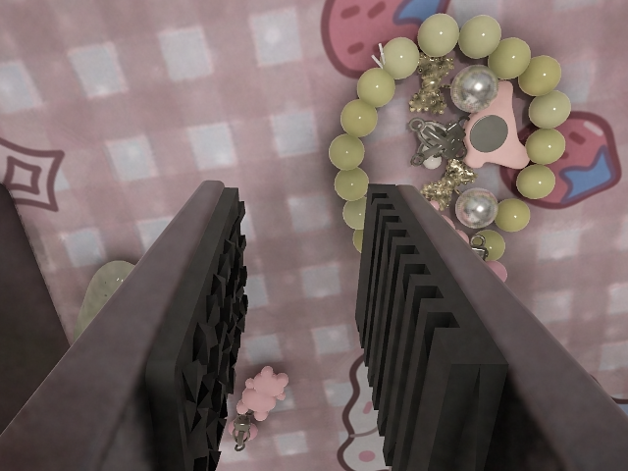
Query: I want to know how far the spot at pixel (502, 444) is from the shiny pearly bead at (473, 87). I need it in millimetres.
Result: 94 millimetres.
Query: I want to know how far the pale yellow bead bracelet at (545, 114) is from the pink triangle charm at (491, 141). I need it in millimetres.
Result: 14 millimetres.
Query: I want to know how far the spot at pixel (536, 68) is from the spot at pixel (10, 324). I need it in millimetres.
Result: 157 millimetres.
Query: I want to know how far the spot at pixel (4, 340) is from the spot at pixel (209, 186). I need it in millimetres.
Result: 100 millimetres.
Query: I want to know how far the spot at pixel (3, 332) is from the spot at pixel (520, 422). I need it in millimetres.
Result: 137 millimetres.
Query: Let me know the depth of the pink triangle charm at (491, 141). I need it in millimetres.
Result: 118 millimetres.
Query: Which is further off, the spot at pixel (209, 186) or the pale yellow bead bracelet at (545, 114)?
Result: The pale yellow bead bracelet at (545, 114).
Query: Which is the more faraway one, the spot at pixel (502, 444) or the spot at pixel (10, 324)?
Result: The spot at pixel (10, 324).
